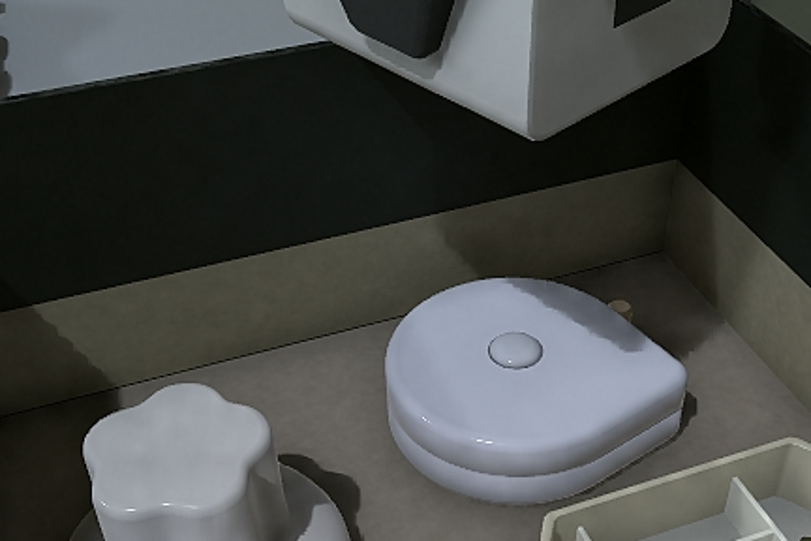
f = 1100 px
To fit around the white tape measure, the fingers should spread 6 cm.
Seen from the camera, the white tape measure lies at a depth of 20 cm.
